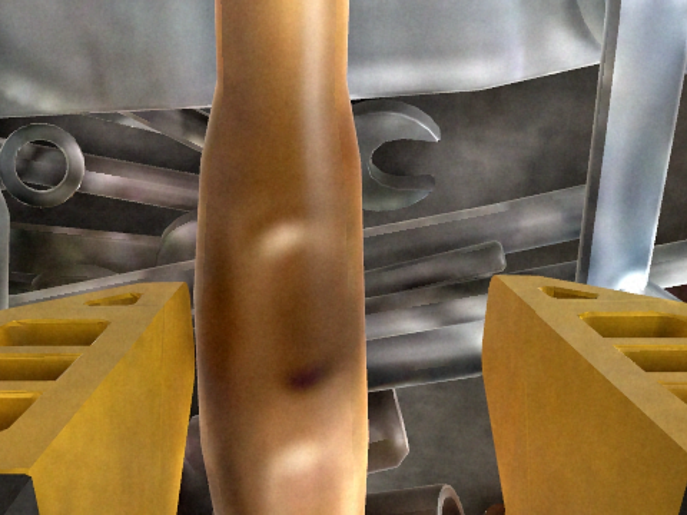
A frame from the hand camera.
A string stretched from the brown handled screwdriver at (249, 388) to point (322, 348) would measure 11 millimetres.
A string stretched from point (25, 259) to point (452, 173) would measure 74 millimetres.
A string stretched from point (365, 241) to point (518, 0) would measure 43 millimetres.
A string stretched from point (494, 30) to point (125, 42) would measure 50 millimetres.
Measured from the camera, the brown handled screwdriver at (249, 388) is 126 millimetres away.
